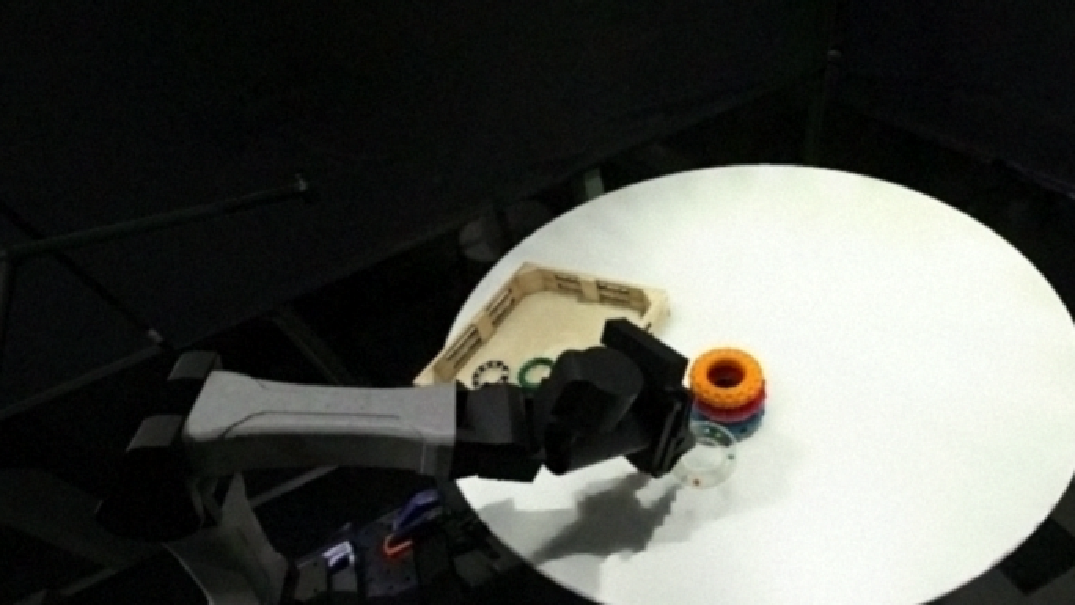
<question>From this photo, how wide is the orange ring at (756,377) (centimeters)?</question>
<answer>8.7</answer>
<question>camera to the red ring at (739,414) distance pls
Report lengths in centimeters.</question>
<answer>61.6</answer>
